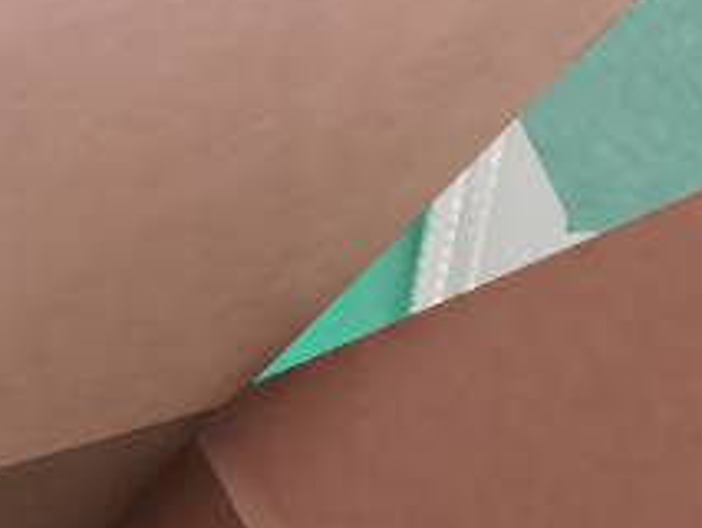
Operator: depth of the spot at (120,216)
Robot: 26.5 centimeters
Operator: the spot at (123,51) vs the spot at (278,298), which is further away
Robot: the spot at (278,298)
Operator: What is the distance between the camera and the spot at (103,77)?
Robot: 23.5 centimeters
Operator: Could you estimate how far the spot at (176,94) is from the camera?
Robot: 24.5 centimeters
